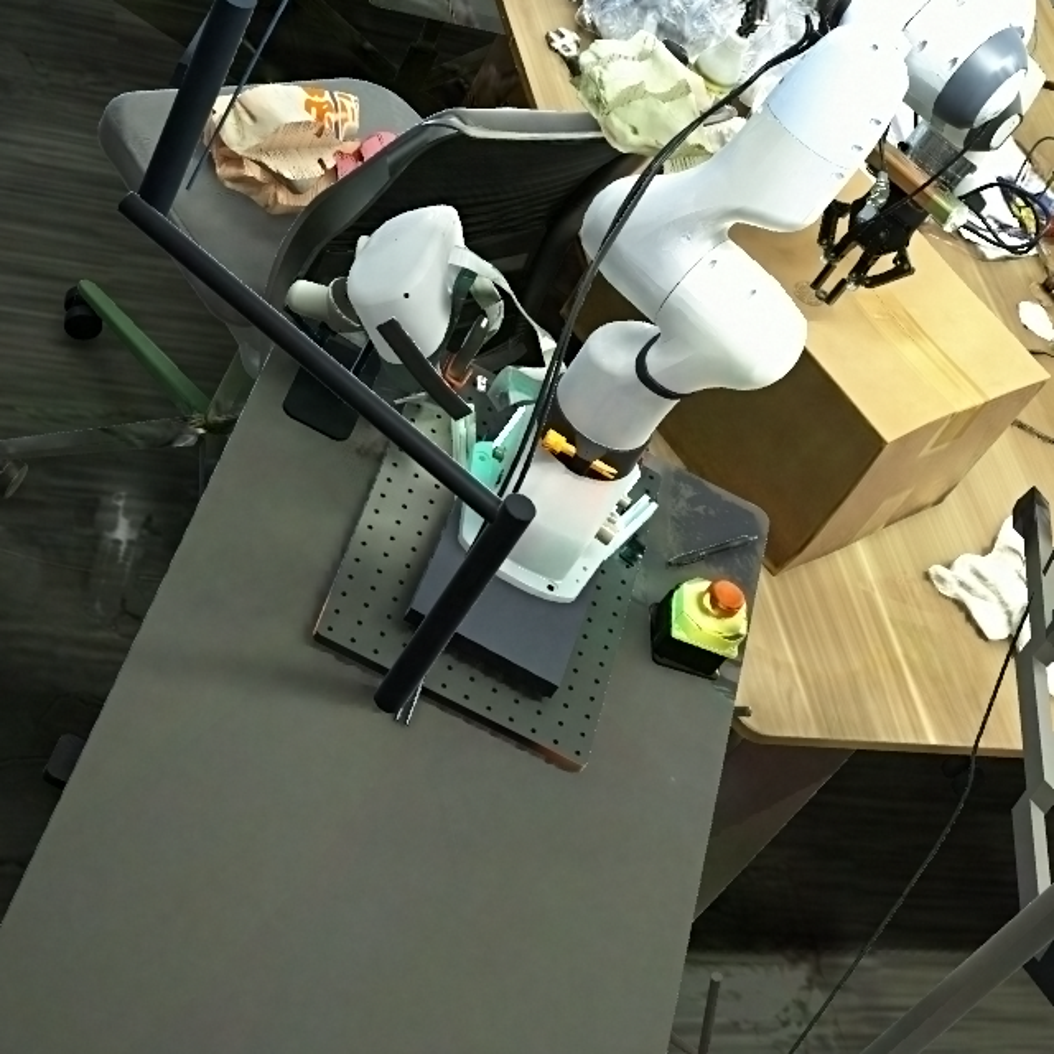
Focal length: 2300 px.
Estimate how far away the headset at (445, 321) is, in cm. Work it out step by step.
Actual size ≈ 15.7 cm
Edges: (384, 368), (503, 278)
Size in pixels = √((503 − 384)² + (368 − 278)²) = 149 px
Depth = focal length × actual size / size in pixels = 2300 × 15.7 / 149 = 242.3 cm
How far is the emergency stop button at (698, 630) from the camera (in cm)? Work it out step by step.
Actual size ≈ 10.6 cm
Edges: (698, 578), (698, 676)
Size in pixels = 676 − 578 = 98 px
Depth = focal length × actual size / size in pixels = 2300 × 10.6 / 98 = 248.8 cm
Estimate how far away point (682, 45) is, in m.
3.501
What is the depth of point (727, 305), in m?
2.205
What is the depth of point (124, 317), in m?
3.569
